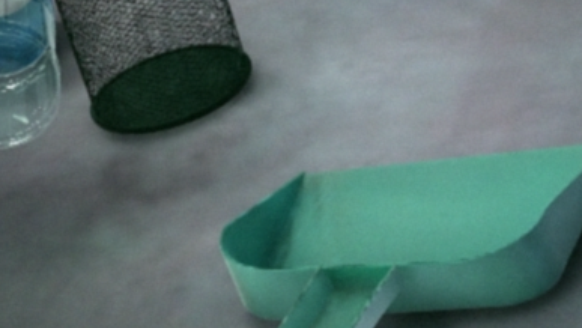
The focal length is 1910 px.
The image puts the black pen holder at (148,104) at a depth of 943 mm.
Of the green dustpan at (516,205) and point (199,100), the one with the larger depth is point (199,100).
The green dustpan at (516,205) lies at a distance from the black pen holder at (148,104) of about 242 mm.
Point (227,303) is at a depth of 768 mm.
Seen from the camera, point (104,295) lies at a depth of 801 mm.
